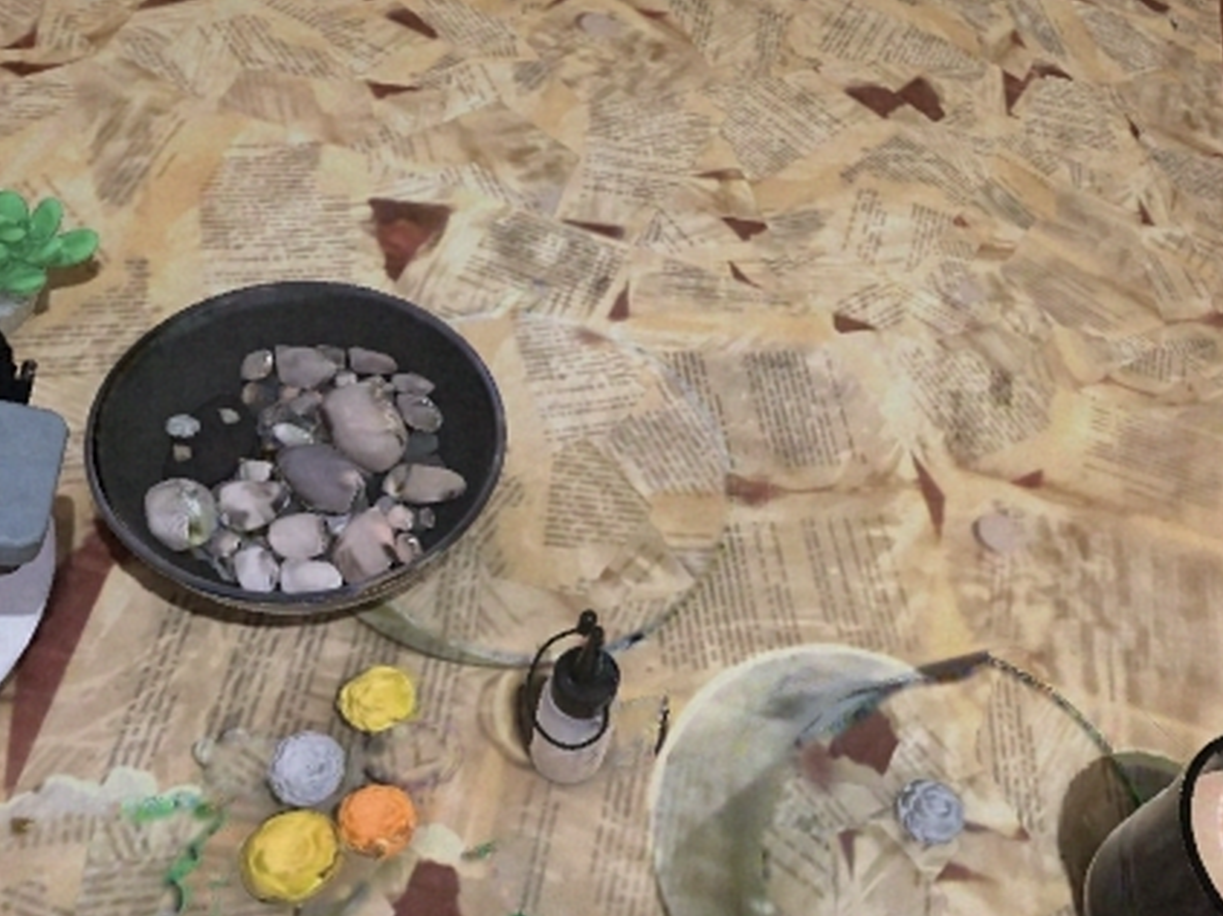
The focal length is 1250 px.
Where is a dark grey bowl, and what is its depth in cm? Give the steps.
Position in the image: (152, 395)
Opposite edges: (84, 447), (506, 447)
Span in pixels = 506 − 84 = 422 px
Actual span ≈ 15.3 cm
Depth = focal length × actual span ÷ span in pixels = 1250 × 15.3 ÷ 422 = 45.3 cm
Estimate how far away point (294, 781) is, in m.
0.44
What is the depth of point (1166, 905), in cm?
43.1
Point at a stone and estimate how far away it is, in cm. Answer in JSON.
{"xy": [169, 511], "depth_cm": 46.4}
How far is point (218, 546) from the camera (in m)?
0.47
